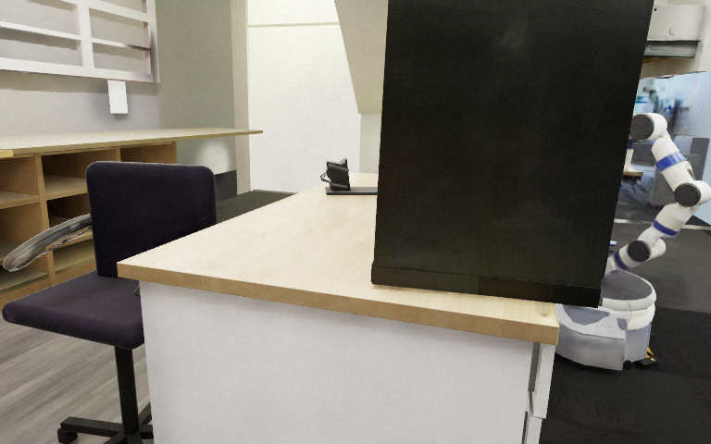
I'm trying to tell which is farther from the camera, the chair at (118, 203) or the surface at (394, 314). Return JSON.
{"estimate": "chair at (118, 203)"}

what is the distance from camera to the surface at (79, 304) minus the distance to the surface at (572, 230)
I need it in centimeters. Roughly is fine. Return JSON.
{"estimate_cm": 58}

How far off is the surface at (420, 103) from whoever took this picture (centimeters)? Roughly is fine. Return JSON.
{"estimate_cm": 77}

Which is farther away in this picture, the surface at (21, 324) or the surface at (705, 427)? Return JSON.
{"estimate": "surface at (705, 427)"}

